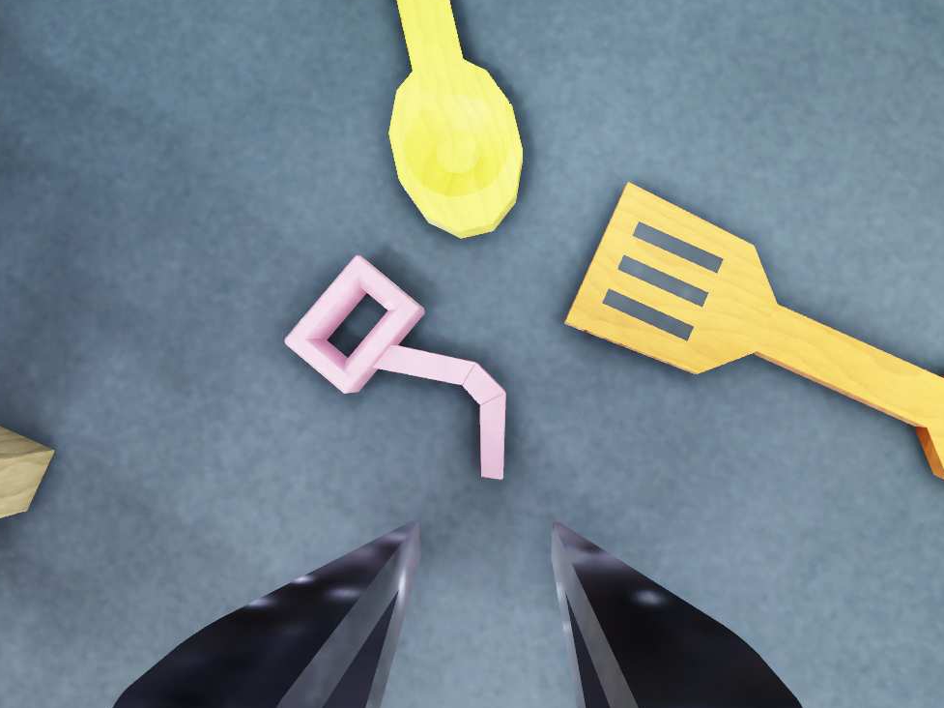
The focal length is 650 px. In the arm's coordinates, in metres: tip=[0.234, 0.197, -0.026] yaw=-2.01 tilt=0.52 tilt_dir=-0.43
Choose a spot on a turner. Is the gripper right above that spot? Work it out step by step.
Turner: at (666, 277)
Where the gripper would land: (492, 500)
Gap right in the image ≈ 0.047 m
Gap up in the image ≈ 0.061 m
Image right, in the arm's axes = (cos(yaw), sin(yaw)) = (cos(-2.01), sin(-2.01)) = (-0.425, -0.905)
Image up, in the arm's axes = (-sin(yaw), cos(yaw)) = (0.905, -0.425)
Move = gap right * image right + gap up * image up = 0.047 * (-0.425, -0.905) + 0.061 * (0.905, -0.425) = (0.035, -0.068) m
New position = tip + move = (0.234, 0.197) + (0.035, -0.068) = (0.269, 0.129) m
Distance to move = sqrt(0.035^2 + (-0.068)^2) = 0.076 m
Lined up (within 0.02 m)? 0.076 >= 0.02, so no
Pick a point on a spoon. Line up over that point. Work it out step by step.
Spoon: at (438, 132)
Where the gripper would land: (492, 500)
Gap right in the image ≈ -0.015 m
Gap up in the image ≈ 0.101 m
Image right, in the arm's axes = (cos(yaw), sin(yaw)) = (cos(-2.01), sin(-2.01)) = (-0.425, -0.905)
Image up, in the arm's axes = (-sin(yaw), cos(yaw)) = (0.905, -0.425)
Move = gap right * image right + gap up * image up = -0.015 * (-0.425, -0.905) + 0.101 * (0.905, -0.425) = (0.098, -0.029) m
New position = tip + move = (0.234, 0.197) + (0.098, -0.029) = (0.332, 0.168) m
Distance to move = sqrt(0.098^2 + (-0.029)^2) = 0.102 m
Already lined up (within 0.02 m)? 0.102 >= 0.02, so no
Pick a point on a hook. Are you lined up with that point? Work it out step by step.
Hook: at (311, 350)
Where the gripper would land: (492, 500)
Gap right in the image ≈ -0.047 m
Gap up in the image ≈ 0.041 m
Image right, in the arm's axes = (cos(yaw), sin(yaw)) = (cos(-2.01), sin(-2.01)) = (-0.425, -0.905)
Image up, in the arm's axes = (-sin(yaw), cos(yaw)) = (0.905, -0.425)
Move = gap right * image right + gap up * image up = -0.047 * (-0.425, -0.905) + 0.041 * (0.905, -0.425) = (0.057, 0.025) m
New position = tip + move = (0.234, 0.197) + (0.057, 0.025) = (0.291, 0.222) m
Distance to move = sqrt(0.057^2 + 0.025^2) = 0.062 m
Lined up (within 0.02 m)? 0.062 >= 0.02, so no
